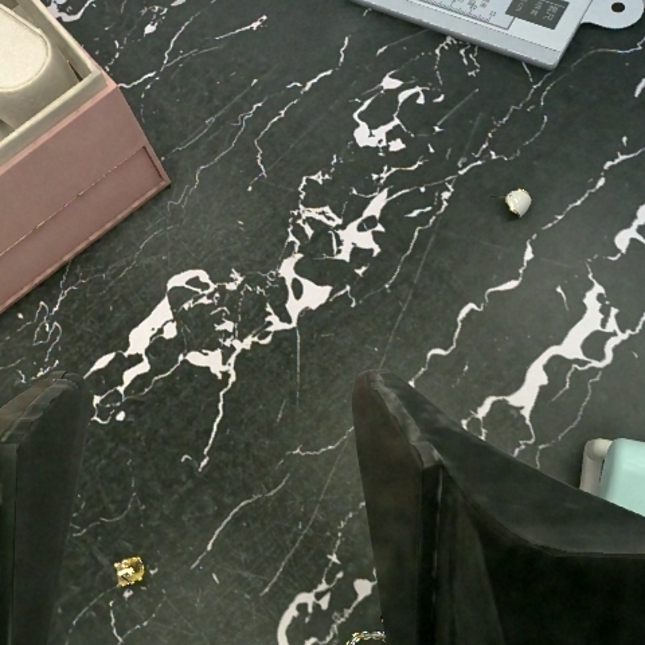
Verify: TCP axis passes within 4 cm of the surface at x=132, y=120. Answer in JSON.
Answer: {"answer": false}
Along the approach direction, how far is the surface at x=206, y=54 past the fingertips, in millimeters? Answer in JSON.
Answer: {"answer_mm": 268}
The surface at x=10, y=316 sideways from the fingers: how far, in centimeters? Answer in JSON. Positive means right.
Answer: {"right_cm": -10.7}
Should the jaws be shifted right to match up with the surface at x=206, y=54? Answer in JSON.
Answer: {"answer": false}
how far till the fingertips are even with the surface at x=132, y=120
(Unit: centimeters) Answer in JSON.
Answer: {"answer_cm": 18.1}
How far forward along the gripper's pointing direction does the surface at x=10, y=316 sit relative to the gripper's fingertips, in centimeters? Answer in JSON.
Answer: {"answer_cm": 14.4}
